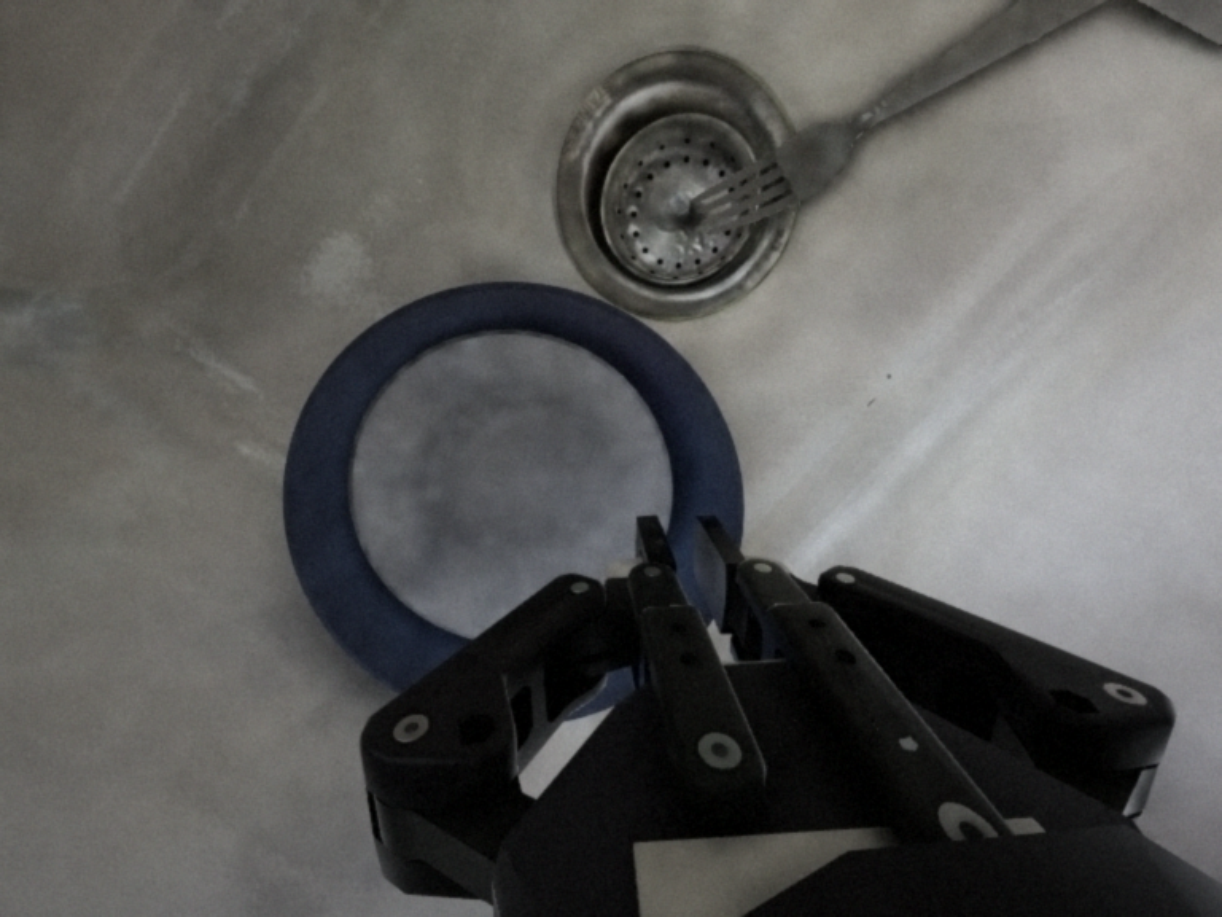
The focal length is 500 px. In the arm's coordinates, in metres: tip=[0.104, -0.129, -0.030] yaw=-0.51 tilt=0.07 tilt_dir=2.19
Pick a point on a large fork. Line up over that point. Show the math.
Large fork: at (1025, 23)
Going straight down, the gripper lands at: (660, 500)
Gap right in the picture ~ 0.148 m
Gap up in the picture ~ 0.193 m
Picture right, in the arm's axes = (cos(yaw), sin(yaw)) = (cos(-0.51), sin(-0.51)) = (0.873, -0.488)
Picture up, in the arm's axes = (-sin(yaw), cos(yaw)) = (0.488, 0.873)
Move = gap right * picture right + gap up * picture up = 0.148 * (0.873, -0.488) + 0.193 * (0.488, 0.873) = (0.223, 0.096) m
Target = tip + move = (0.104, -0.129) + (0.223, 0.096) = (0.327, -0.033) m
Length of the move = sqrt(0.223**2 + 0.096**2) = 0.243 m
Lined up already (within 0.02 m)? 0.243 >= 0.02, so no
